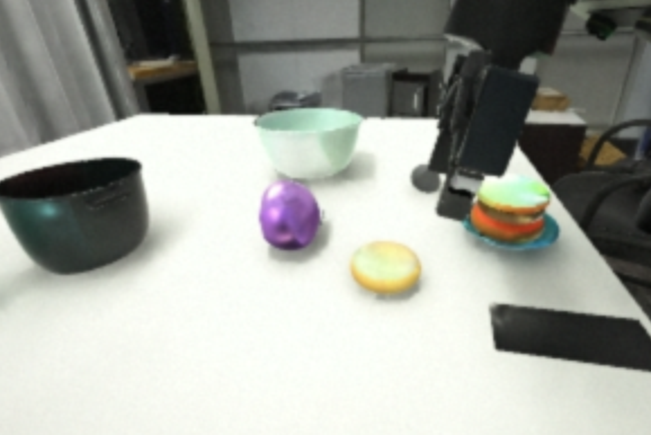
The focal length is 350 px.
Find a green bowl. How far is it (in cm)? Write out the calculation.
Location: (300, 154)
Edges: (261, 143), (355, 143)
Size in pixels = 355 - 261 = 94 px
Actual size ≈ 13.4 cm
Depth = focal length * actual size / size in pixels = 350 * 13.4 / 94 = 49.9 cm
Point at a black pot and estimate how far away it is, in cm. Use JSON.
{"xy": [70, 233], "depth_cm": 30.7}
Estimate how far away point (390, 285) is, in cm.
28.0
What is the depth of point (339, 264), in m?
0.329
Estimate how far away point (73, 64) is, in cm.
110.1
